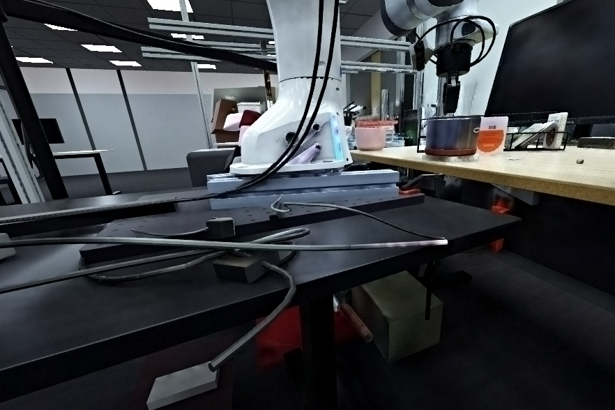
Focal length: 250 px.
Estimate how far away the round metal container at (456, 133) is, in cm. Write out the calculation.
True size ≈ 8.5 cm
Opposite edges: (452, 115), (452, 156)
Size in pixels = 156 − 115 = 41 px
Distance from the camera = focal length × true size ÷ size in pixels = 250 × 8.5 ÷ 41 = 51.8 cm
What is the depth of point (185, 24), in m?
1.055
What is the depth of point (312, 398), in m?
0.637
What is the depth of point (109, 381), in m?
0.927
